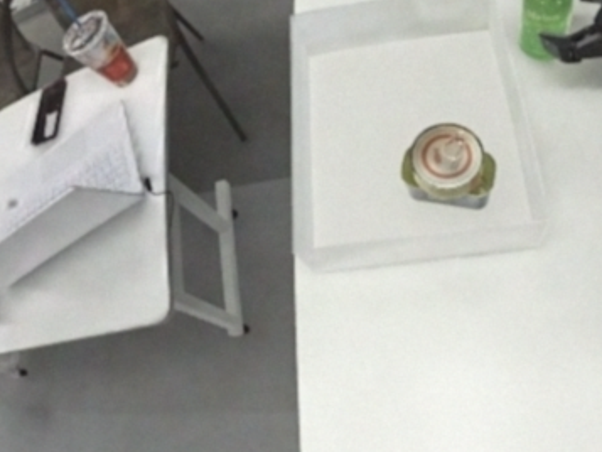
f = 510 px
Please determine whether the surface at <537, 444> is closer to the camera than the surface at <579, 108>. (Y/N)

Y.

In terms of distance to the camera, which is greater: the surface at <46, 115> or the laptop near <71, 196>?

The surface at <46, 115>.

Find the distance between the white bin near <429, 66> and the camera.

25.8in.

